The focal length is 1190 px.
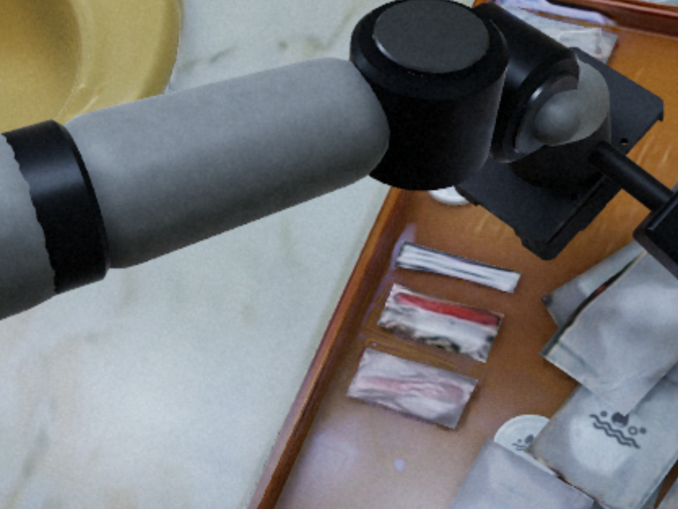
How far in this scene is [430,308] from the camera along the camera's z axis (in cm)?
75.3

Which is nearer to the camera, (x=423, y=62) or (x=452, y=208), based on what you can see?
(x=423, y=62)

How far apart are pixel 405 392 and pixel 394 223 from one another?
0.389 ft

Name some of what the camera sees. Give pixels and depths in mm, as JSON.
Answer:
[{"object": "flat packet", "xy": [626, 459], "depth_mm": 680}]

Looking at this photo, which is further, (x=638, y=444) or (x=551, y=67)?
(x=638, y=444)

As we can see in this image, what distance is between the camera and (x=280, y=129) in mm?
450

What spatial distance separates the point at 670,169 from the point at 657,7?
11.8 centimetres

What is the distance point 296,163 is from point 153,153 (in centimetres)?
5.7

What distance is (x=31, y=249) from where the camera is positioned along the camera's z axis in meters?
0.414

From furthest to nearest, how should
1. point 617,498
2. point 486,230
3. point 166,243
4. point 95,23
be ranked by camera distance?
point 95,23 → point 486,230 → point 617,498 → point 166,243

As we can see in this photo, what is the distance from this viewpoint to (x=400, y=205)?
30.97 inches

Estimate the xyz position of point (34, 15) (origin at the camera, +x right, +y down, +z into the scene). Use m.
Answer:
(-0.260, -0.204, 1.011)

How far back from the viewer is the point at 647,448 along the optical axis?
0.681 meters

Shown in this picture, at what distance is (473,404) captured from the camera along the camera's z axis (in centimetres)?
72.4

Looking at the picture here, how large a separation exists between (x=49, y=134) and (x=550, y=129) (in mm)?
219

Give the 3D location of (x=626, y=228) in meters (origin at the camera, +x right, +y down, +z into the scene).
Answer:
(0.182, -0.016, 0.764)

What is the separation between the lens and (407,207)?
79.8 centimetres

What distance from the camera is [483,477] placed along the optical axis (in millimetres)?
693
